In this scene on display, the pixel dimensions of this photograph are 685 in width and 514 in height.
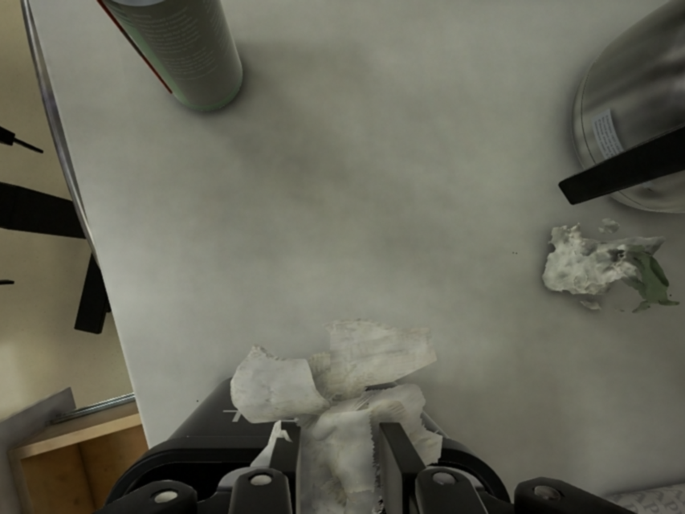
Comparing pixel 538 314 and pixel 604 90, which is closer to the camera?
pixel 604 90

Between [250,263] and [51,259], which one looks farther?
[51,259]

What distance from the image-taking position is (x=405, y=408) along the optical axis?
13.2cm

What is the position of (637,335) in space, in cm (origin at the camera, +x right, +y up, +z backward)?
(26.4, -7.1, -36.8)

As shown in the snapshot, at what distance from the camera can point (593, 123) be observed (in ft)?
1.07

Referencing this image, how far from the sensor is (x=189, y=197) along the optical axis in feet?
1.10

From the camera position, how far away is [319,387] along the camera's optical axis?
0.13 metres

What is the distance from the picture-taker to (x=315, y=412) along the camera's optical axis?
0.409 feet

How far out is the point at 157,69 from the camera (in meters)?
0.27

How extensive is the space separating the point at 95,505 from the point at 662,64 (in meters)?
0.72

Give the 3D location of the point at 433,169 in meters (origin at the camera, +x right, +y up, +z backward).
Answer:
(0.080, 0.079, -0.355)

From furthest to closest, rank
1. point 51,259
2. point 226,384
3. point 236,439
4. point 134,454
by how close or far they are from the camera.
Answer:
point 51,259 → point 134,454 → point 226,384 → point 236,439

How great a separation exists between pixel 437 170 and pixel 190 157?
22.0cm

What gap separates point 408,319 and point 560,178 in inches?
7.39

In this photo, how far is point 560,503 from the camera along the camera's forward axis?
0.251 feet

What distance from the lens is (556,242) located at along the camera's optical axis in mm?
351

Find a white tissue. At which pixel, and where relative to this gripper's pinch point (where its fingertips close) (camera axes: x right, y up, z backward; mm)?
(579, 264), offset (188, 58, -194)

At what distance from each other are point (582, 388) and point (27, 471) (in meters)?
0.56
